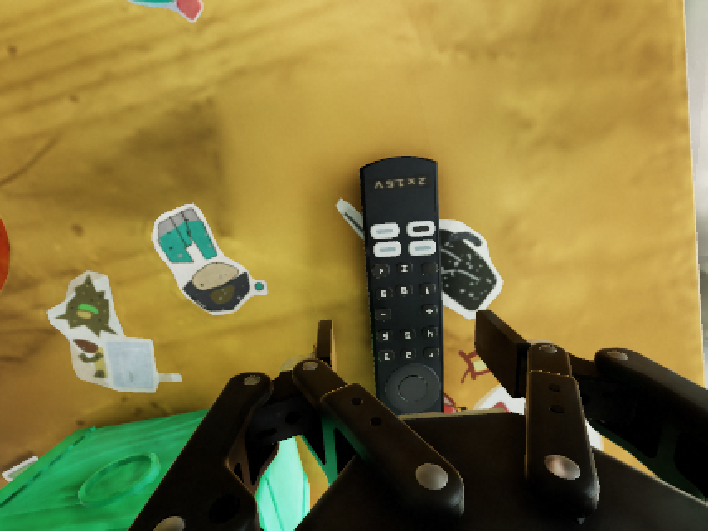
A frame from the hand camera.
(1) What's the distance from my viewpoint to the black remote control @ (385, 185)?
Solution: 15.9 centimetres.
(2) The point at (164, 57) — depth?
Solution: 15.7 centimetres.
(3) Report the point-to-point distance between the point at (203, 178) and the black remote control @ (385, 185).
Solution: 9.0 centimetres.
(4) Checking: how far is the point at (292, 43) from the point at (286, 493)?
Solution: 20.9 centimetres.
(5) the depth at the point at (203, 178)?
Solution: 17.0 centimetres.
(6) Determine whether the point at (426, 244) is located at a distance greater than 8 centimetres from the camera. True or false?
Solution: True.
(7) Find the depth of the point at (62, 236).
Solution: 17.5 centimetres.
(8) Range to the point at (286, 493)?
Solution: 16.3 centimetres.
